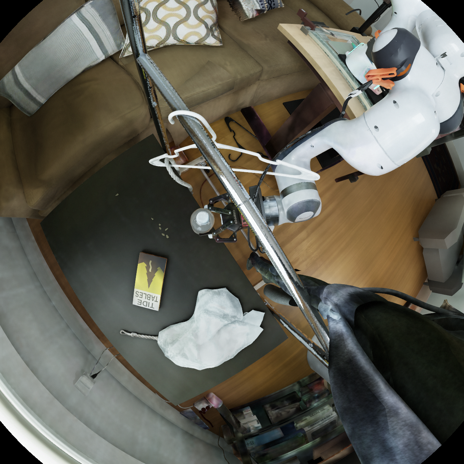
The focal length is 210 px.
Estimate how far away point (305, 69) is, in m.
0.860
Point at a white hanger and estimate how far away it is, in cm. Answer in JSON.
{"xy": [315, 176], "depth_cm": 38.6}
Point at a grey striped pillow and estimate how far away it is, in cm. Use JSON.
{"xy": [82, 56], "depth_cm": 48.7}
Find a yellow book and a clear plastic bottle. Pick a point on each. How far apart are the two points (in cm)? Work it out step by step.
Yellow book: pixel (152, 296), depth ≈ 60.3 cm
Clear plastic bottle: pixel (204, 228), depth ≈ 48.6 cm
Difference in the image plane ≈ 28.5 cm
Depth difference = 60.3 − 48.6 = 11.7 cm
Distance = √(difference in the image plane² + depth difference²) = √(28.5² + 11.7²) = 30.8 cm
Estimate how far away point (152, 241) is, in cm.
62.6
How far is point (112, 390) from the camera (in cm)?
74.0
